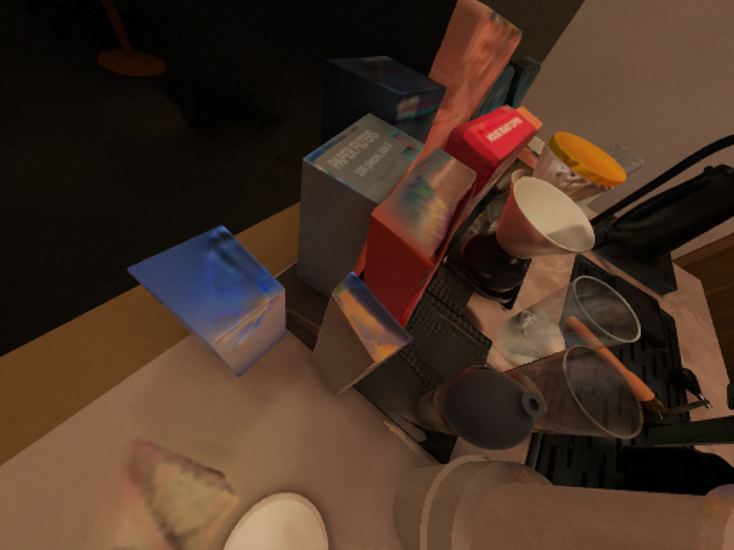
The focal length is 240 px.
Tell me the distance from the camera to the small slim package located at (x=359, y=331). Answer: Somewhere near 13 centimetres.
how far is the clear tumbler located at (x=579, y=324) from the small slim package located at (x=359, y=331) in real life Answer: My estimate is 22 centimetres.
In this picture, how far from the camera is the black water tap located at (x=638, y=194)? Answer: 39 centimetres or so.
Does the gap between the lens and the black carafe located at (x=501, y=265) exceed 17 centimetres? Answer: yep
